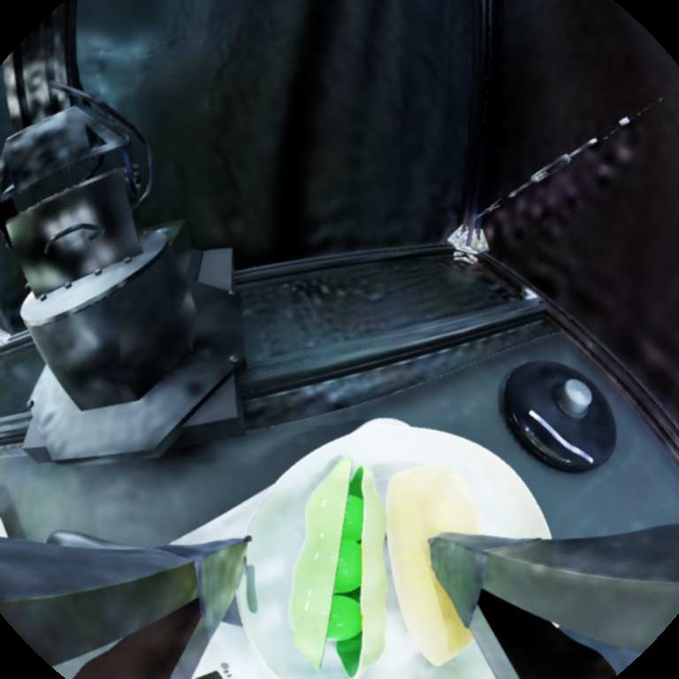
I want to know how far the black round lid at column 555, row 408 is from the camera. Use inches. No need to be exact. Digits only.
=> 7
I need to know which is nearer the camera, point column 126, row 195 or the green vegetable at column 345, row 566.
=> green vegetable at column 345, row 566
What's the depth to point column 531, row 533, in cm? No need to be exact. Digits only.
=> 9
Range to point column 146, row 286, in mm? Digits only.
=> 150
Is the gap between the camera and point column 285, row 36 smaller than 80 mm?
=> No
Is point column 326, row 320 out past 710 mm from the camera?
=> No
